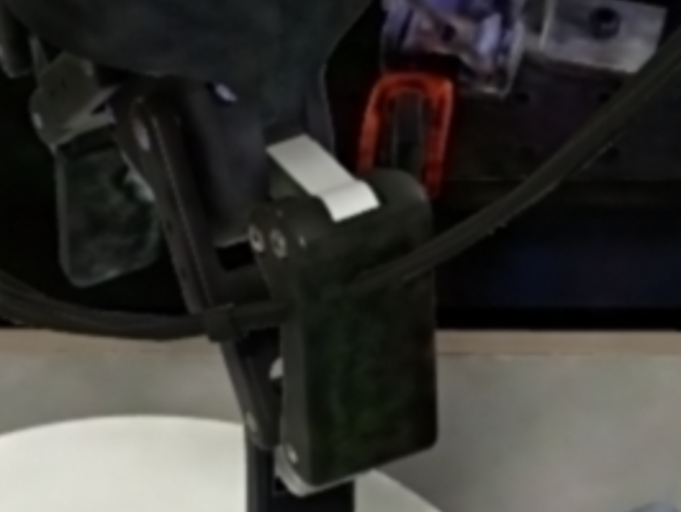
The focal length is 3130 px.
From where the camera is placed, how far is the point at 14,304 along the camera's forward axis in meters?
0.581

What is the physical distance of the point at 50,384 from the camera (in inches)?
33.40

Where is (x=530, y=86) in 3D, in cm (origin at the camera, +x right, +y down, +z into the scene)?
(5.8, -5.2, 96.9)

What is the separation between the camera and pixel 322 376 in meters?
0.565

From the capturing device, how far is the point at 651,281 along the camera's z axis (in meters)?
0.924

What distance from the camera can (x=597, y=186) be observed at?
3.081ft

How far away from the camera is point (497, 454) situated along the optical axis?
2.735 feet

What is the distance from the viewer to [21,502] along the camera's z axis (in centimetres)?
79.2

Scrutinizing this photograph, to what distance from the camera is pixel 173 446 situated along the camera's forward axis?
2.627ft

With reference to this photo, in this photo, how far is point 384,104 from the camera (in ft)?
3.115
